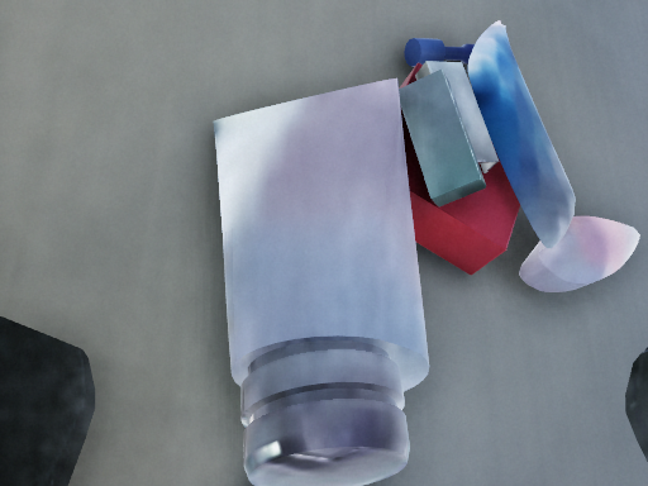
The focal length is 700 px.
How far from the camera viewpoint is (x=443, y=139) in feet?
0.542

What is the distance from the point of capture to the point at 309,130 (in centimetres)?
15.8

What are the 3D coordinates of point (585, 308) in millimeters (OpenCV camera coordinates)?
(72, 18, 195)

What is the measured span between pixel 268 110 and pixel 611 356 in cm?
11.3

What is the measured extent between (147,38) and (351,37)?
0.198ft

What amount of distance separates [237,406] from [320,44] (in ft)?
0.352

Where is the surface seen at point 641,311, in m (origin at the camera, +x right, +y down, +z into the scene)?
(0.091, 0.020, 0.202)

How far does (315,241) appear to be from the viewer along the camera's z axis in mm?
132

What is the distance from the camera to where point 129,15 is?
181 mm

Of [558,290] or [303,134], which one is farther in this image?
[558,290]

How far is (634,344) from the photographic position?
195mm

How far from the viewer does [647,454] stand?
99mm

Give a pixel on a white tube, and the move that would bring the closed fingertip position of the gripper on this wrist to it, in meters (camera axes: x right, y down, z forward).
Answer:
(344, 181), offset (0.000, -0.026, 0.042)

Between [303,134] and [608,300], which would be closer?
[303,134]

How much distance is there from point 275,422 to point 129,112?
0.089m

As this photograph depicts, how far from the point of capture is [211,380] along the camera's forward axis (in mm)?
148

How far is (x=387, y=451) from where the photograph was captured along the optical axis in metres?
0.118
